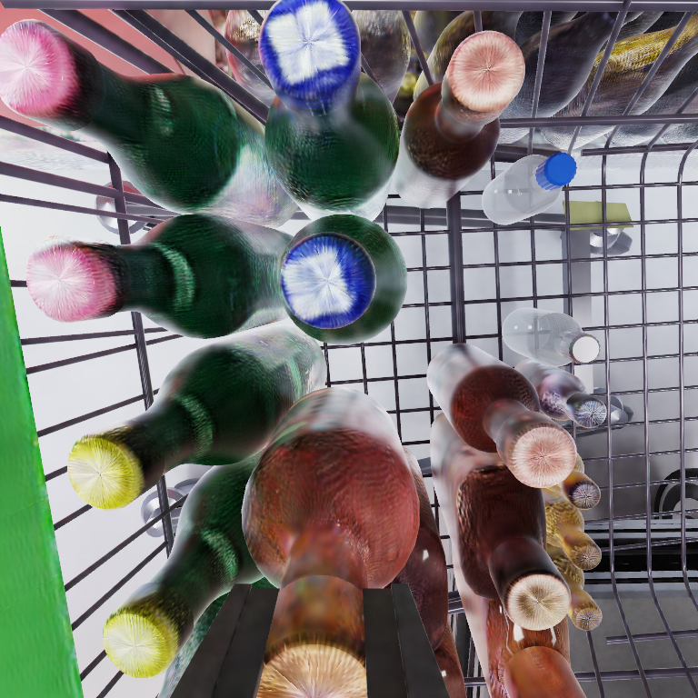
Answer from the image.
Which is more close to camera, the reddish-brown bottle at x=325, y=523 or the green bottle at x=259, y=378? Use a full sentence.

The reddish-brown bottle at x=325, y=523 and the green bottle at x=259, y=378 differ in depth, and the closer of them is the reddish-brown bottle.

Which is more close to camera, pixel x=618, y=249 or pixel x=301, y=461? Use a full sentence.

Pixel x=618, y=249 and pixel x=301, y=461 differ in depth, and the closer of them is pixel x=301, y=461.

Which is more close to camera, pixel x=121, y=645 or pixel x=322, y=107? Use a full sentence.

Pixel x=121, y=645 and pixel x=322, y=107 differ in depth, and the closer of them is pixel x=322, y=107.

For this image, determine the depth of pixel x=157, y=183. Tell me briefly.

The photo places pixel x=157, y=183 at a depth of 22.1 centimeters.

Pixel x=375, y=433 — depth? Tell me briefly.

The camera's distance to pixel x=375, y=433 comes out to 20.3 centimeters.

Depth estimate for pixel x=209, y=397, please. Use a full sentence.

Seen from the camera, pixel x=209, y=397 lies at a depth of 22.2 centimeters.

What's the 3D distance pixel x=301, y=461 to the green bottle at x=259, y=378? Use a full sentence.

The 3D distance between pixel x=301, y=461 and the green bottle at x=259, y=378 comes to 7.6 centimeters.

